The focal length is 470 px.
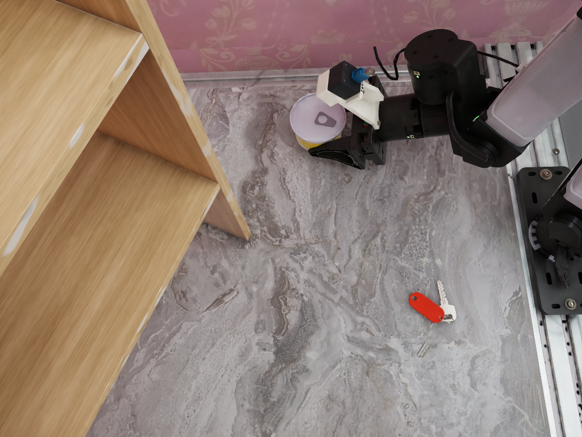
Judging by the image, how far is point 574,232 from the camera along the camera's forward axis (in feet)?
1.65

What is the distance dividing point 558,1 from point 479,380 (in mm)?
525

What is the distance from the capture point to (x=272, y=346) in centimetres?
60.7

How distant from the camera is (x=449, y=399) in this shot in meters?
0.58

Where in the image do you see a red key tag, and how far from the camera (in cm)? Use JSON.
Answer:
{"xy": [421, 304], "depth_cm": 61.0}

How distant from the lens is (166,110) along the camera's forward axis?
33.7 centimetres

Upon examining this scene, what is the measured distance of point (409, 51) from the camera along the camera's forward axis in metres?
0.52

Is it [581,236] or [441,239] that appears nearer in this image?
[581,236]

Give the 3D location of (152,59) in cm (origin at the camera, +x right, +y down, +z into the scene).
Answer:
(-8.1, -9.2, 27.4)

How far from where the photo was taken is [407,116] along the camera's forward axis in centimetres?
57.3

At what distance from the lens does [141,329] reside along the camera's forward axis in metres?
0.42

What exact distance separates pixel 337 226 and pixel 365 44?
0.30m

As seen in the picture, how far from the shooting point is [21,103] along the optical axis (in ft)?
0.79

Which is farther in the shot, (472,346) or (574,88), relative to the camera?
(472,346)

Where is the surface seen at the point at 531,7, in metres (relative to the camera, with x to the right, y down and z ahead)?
(0.338, -0.297, 0.665)

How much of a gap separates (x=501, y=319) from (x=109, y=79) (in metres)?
0.55

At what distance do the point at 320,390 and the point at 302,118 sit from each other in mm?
351

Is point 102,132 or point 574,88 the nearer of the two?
point 574,88
